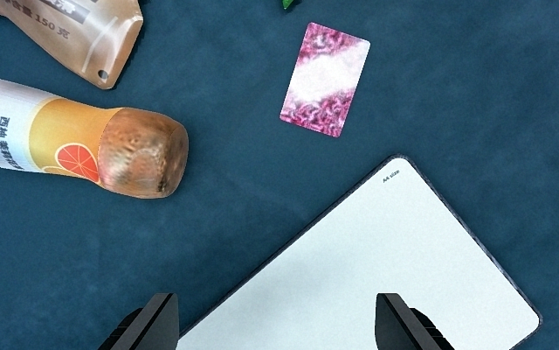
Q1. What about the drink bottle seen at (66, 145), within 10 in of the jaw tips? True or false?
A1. true

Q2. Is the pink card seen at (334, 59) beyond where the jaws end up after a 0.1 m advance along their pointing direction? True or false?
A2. true

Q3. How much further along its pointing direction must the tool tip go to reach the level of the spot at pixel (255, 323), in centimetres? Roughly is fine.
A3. 15 cm

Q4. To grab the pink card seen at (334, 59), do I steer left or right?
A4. right

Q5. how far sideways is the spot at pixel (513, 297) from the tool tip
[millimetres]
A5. right 219 mm

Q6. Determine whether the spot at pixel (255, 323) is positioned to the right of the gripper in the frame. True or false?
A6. false

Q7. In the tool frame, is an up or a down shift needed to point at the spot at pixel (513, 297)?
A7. down

